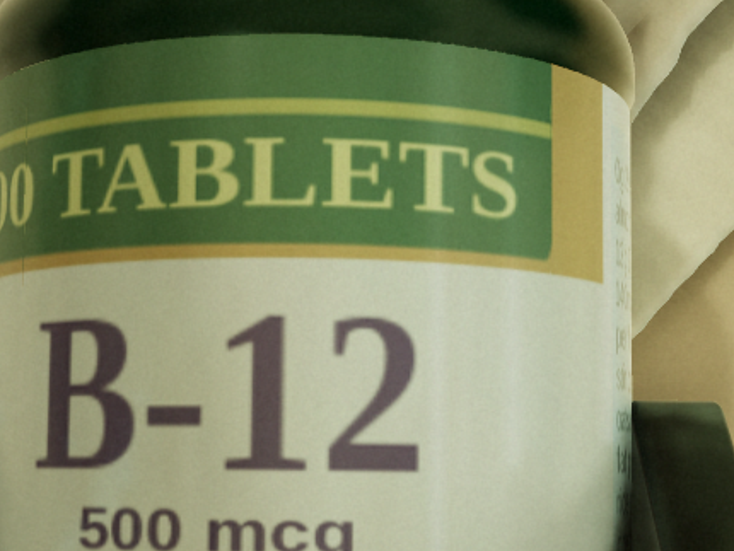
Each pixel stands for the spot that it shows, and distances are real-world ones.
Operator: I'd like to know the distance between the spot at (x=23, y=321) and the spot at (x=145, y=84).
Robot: approximately 1.8 cm
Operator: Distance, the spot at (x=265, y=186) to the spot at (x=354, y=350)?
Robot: approximately 1.2 cm
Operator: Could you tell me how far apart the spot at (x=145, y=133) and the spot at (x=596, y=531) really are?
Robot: approximately 4.0 cm
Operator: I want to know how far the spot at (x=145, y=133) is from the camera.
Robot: approximately 9.8 cm
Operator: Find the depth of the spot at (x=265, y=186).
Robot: approximately 9.6 cm
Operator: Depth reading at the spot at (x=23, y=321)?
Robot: approximately 10.3 cm
